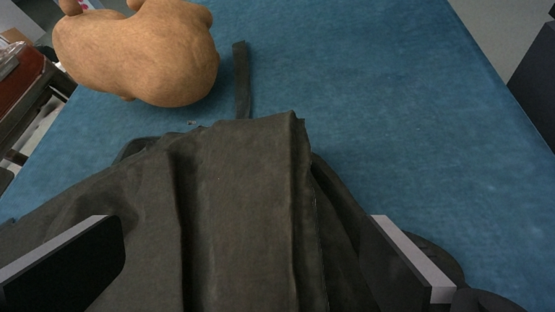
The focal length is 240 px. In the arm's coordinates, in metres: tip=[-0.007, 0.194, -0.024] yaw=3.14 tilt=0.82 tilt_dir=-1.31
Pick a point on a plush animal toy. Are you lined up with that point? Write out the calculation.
Plush animal toy: pixel (137, 57)
Going straight down, the gripper lands at: (268, 249)
Offset right in the picture ~ -0.163 m
Offset up in the picture ~ 0.224 m
Picture right, in the arm's axes = (cos(yaw), sin(yaw)) = (cos(3.14), sin(3.14)) = (-1.000, 0.002)
Picture up, in the arm's axes = (-sin(yaw), cos(yaw)) = (-0.002, -1.000)
Move = offset right * picture right + offset up * picture up = -0.163 * (-1.000, 0.002) + 0.224 * (-0.002, -1.000) = (0.163, -0.224) m
Goal = tip + move = (-0.007, 0.194) + (0.163, -0.224) = (0.156, -0.030) m
Distance to move = sqrt(0.163**2 + (-0.224)**2) = 0.277 m
Lined up (within 0.02 m)? 0.277 >= 0.02, so no
